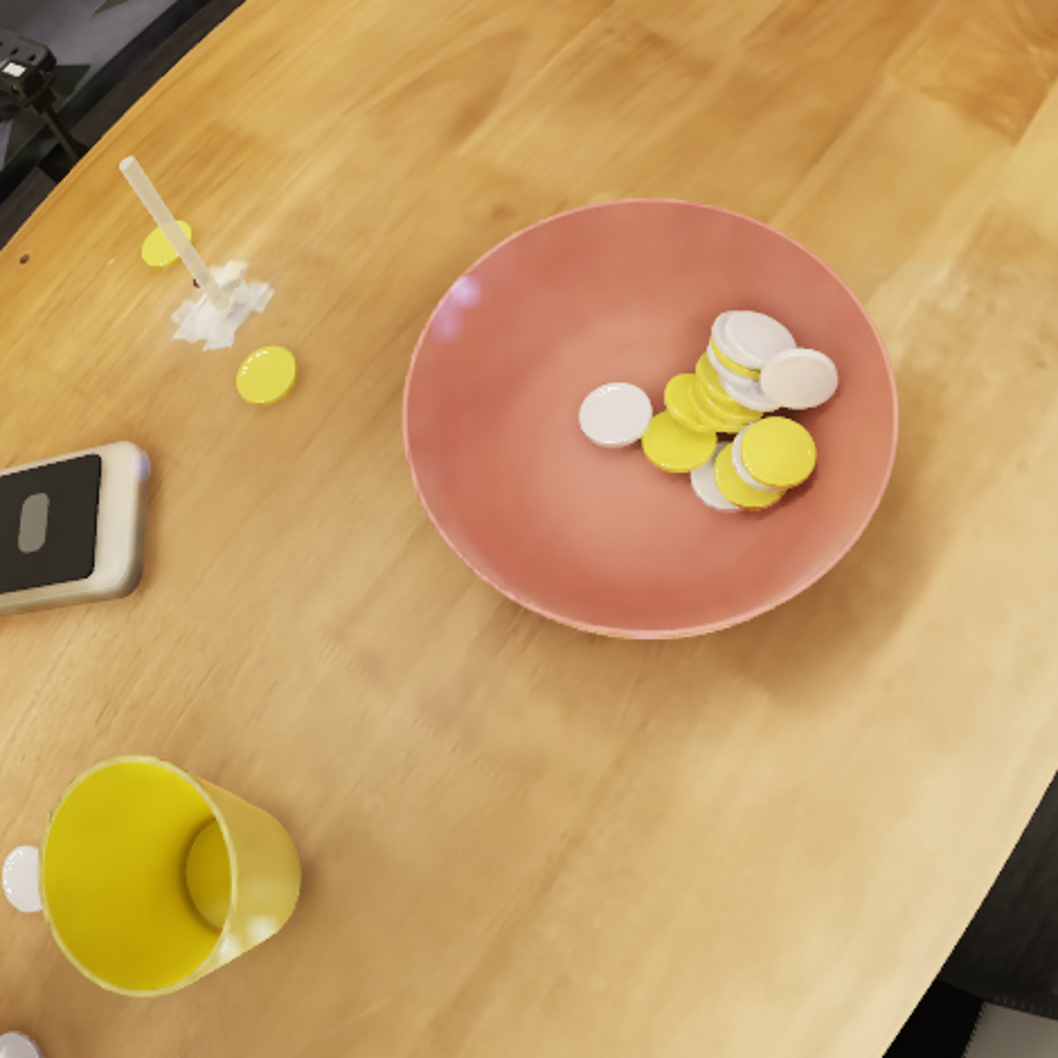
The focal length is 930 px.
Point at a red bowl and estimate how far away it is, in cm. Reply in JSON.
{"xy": [554, 487], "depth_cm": 36.2}
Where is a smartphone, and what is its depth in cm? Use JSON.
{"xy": [3, 559], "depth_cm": 36.5}
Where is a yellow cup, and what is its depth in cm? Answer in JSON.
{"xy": [154, 849], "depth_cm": 32.5}
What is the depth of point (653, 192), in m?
0.39
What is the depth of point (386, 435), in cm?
37.7
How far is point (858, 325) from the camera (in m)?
0.31
